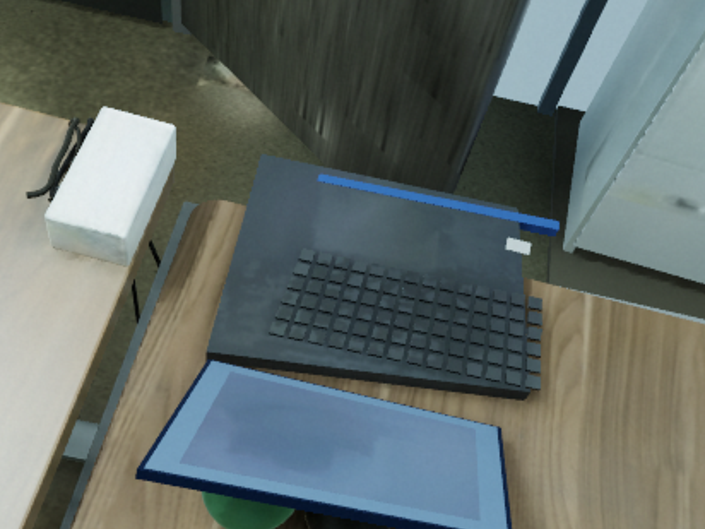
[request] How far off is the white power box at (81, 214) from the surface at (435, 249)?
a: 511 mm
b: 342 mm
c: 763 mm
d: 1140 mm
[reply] b
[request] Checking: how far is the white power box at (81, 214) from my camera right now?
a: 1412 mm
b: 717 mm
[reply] b
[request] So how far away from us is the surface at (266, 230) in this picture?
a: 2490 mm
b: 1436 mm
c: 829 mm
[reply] c
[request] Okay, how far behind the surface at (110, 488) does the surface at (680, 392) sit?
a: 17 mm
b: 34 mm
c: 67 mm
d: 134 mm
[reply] d
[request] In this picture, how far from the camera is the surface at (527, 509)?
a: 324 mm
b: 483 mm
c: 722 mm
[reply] c
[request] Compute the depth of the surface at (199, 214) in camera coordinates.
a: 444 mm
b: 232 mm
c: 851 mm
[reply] c
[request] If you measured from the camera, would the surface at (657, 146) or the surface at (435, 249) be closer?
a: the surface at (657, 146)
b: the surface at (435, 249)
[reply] b
